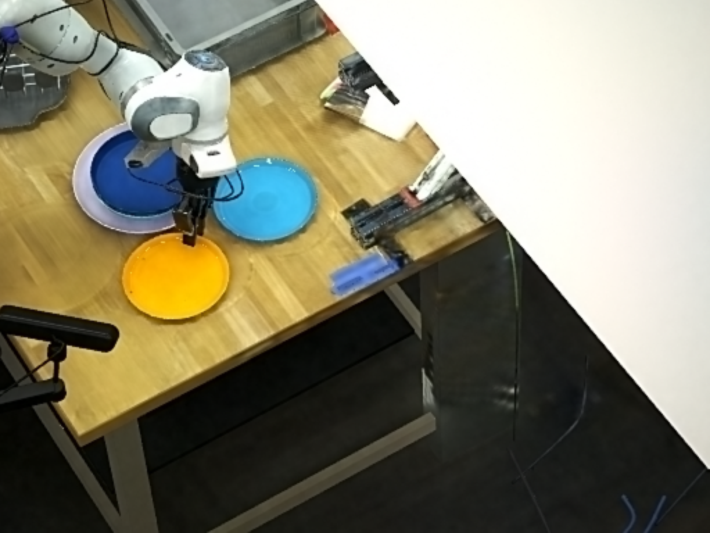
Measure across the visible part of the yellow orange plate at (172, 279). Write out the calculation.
Physical size: about 17.8 cm
Opposite edges: (122, 275), (228, 275)
Size in the image = 228 - 122 = 106 px
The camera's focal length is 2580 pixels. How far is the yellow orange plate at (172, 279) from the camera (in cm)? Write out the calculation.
Distance from the camera = focal length * physical size / size in the image = 2580 * 17.8 / 106 = 433.2 cm
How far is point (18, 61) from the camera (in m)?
4.565
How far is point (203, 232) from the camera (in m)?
4.321
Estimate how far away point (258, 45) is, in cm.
453.4
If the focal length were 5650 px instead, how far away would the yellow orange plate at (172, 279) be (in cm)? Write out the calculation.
Distance from the camera = focal length * physical size / size in the image = 5650 * 17.8 / 106 = 948.8 cm
